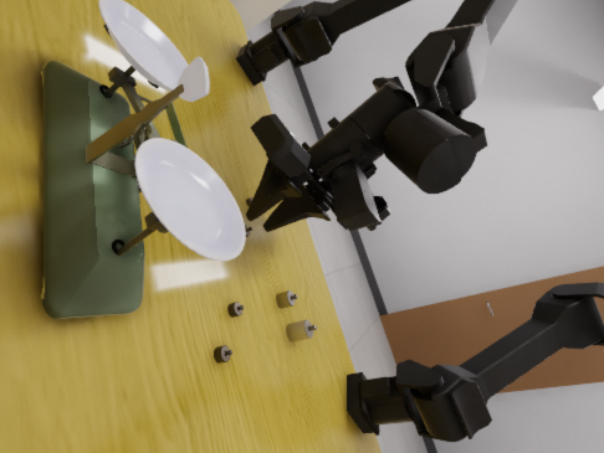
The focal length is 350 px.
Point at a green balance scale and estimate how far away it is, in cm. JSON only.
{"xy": [96, 166], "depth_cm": 23.4}
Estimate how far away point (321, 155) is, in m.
0.365
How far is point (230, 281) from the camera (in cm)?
37.9
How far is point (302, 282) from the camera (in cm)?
54.0
